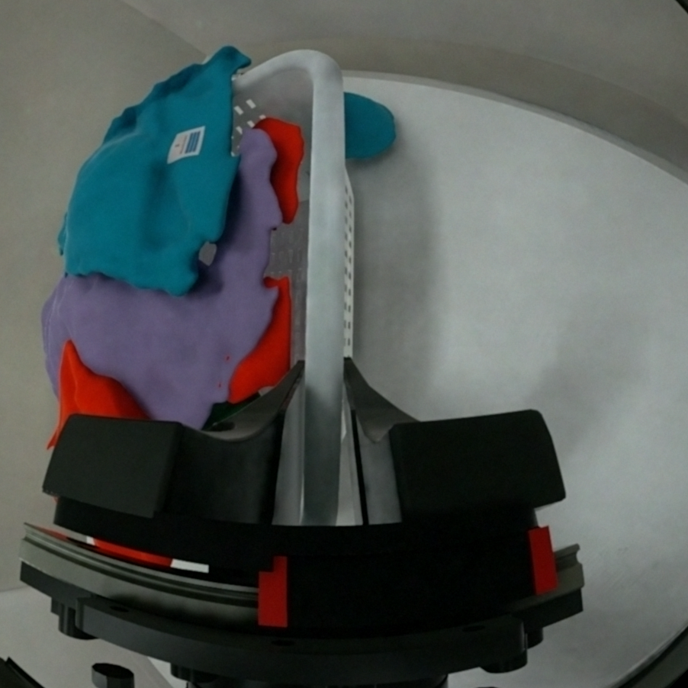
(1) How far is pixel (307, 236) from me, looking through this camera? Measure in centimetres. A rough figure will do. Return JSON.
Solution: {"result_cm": 24}
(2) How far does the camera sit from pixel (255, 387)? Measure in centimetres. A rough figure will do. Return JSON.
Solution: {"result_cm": 14}
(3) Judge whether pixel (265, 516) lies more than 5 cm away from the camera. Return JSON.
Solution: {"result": true}
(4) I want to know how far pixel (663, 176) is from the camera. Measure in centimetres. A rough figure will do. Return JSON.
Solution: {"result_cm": 12}
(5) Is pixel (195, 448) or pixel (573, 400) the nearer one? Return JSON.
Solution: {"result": "pixel (195, 448)"}
